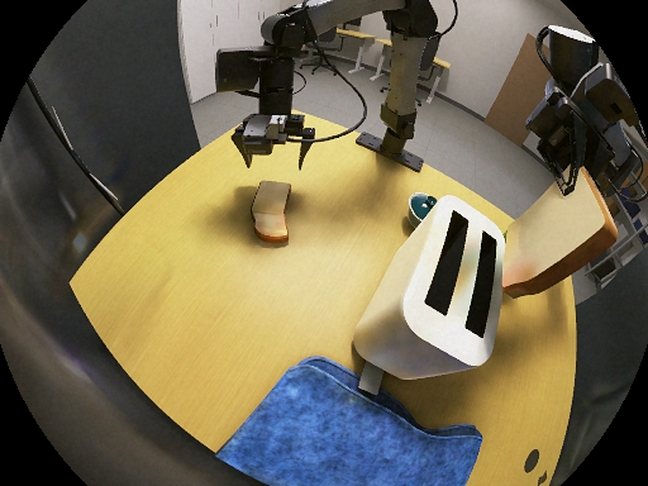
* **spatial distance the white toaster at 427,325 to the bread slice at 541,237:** 13 cm
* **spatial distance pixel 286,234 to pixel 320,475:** 37 cm
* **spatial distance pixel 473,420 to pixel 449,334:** 28 cm
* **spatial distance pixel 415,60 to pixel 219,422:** 71 cm
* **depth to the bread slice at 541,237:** 14 cm
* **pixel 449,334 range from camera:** 18 cm
